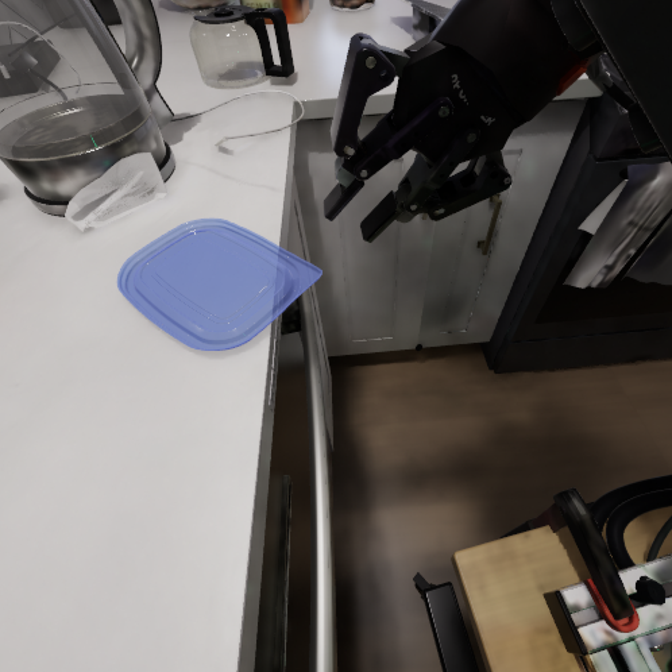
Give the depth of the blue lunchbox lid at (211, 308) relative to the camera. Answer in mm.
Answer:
Approx. 303 millimetres.
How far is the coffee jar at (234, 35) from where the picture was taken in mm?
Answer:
Approx. 512 millimetres.
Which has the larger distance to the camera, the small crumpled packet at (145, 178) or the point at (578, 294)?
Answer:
The point at (578, 294).
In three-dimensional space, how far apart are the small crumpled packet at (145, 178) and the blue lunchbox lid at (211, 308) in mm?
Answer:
Approx. 210 millimetres.
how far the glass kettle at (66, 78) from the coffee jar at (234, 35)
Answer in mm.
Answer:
Approx. 315 millimetres.
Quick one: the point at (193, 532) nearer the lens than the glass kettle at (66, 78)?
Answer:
Yes.
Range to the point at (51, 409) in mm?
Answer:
Approx. 274 millimetres.
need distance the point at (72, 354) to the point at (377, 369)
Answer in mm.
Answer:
Approx. 1072 millimetres.
